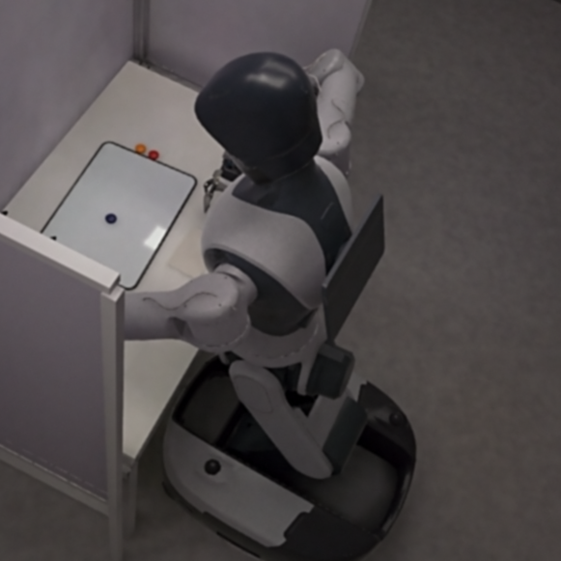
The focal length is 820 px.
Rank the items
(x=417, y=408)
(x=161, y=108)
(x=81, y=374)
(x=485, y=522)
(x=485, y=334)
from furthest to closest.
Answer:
(x=485, y=334) → (x=417, y=408) → (x=485, y=522) → (x=161, y=108) → (x=81, y=374)

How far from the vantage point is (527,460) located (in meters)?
2.873

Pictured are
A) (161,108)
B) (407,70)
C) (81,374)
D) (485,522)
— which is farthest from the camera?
(407,70)

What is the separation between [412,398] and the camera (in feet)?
9.590

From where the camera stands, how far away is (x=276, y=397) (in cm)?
197.5

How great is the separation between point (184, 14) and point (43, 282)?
56.07 inches

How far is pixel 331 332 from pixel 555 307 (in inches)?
75.05

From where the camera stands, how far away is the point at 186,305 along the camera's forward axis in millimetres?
1483

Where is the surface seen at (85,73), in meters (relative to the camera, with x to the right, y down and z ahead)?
(-0.543, -0.575, 2.283)

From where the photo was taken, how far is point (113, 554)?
235.1 centimetres

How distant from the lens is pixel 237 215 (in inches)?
61.19

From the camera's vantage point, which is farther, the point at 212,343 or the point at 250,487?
the point at 250,487

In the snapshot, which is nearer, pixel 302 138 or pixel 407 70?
pixel 302 138

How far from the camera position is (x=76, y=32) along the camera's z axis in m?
2.125

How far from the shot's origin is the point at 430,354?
3.027m

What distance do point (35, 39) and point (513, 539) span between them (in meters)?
2.125

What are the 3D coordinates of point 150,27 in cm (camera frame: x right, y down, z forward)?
(-39.3, -76.3, 247.6)

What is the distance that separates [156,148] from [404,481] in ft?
4.043

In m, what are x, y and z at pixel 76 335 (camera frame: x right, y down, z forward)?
(-0.310, 0.084, 1.243)

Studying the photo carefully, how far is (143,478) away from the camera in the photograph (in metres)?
2.618

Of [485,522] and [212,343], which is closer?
[212,343]

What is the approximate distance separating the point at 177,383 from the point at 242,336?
0.531 m

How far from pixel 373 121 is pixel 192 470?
1892 mm
